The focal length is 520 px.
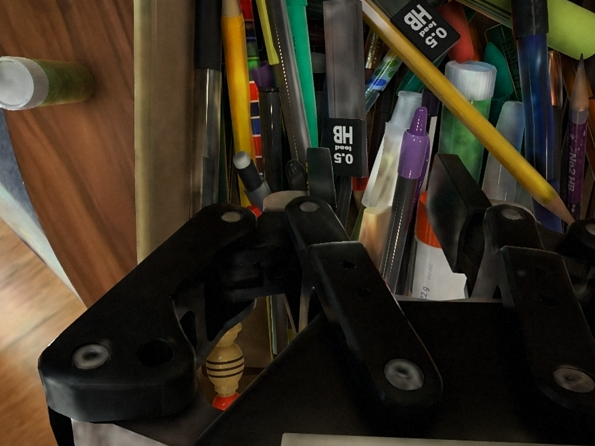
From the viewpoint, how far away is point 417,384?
0.243 ft

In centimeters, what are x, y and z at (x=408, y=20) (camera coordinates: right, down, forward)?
(4.4, -8.0, 20.5)

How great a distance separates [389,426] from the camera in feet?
0.24

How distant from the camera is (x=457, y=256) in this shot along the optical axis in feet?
0.47

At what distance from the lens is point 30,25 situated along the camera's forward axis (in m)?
0.24

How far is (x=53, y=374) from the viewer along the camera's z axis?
0.255 ft

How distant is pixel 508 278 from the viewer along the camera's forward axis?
0.323ft

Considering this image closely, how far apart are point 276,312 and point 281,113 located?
8.8 centimetres

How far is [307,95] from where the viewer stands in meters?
0.21

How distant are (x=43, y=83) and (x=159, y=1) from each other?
71 millimetres

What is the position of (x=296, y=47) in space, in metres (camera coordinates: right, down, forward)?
(0.000, -0.068, 0.200)

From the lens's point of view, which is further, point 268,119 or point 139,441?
point 268,119

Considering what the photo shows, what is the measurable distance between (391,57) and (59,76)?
5.30 inches

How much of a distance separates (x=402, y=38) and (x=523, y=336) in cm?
15.1

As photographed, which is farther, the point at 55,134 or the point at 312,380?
the point at 55,134

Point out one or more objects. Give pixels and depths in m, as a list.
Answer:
- green cylinder (31,77): 0.185 m
- lead case (345,38): 0.203 m
- yellow pencil (377,25): 0.207 m

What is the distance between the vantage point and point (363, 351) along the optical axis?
0.258 ft

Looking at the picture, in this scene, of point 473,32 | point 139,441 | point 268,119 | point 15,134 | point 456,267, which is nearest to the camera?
point 139,441
